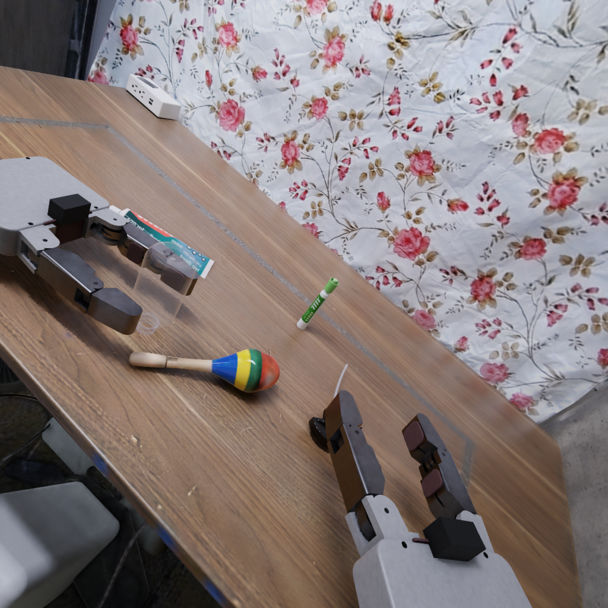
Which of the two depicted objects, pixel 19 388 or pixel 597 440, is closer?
pixel 597 440

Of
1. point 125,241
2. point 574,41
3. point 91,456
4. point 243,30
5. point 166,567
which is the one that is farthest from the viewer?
point 166,567

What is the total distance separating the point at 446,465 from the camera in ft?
1.38

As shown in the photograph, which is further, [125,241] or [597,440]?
[597,440]

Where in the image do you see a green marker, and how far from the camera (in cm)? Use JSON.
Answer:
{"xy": [318, 304], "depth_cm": 66.1}

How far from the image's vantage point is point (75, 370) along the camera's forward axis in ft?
1.42

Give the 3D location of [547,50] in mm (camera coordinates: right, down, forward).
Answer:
(452, -471, 695)

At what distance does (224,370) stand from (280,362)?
5.15 inches

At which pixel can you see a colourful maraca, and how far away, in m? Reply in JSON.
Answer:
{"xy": [247, 378], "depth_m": 0.496}

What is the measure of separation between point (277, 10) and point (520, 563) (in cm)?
119.8

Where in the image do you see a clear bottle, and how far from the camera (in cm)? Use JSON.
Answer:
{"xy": [159, 295], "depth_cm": 44.2}

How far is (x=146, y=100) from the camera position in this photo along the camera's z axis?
3.393ft

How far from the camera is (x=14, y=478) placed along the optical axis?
103.0 centimetres

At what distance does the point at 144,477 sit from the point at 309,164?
2.682ft

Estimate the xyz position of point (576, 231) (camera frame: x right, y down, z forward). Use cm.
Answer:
(55.6, -14.8, 76.4)

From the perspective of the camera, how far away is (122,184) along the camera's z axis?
2.408 feet

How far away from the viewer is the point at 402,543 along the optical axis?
30.6cm

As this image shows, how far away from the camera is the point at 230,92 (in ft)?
3.28

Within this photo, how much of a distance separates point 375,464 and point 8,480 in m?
1.15

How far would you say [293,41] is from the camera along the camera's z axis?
90.2cm

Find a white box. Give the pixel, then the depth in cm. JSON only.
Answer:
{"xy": [155, 93], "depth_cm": 102.7}
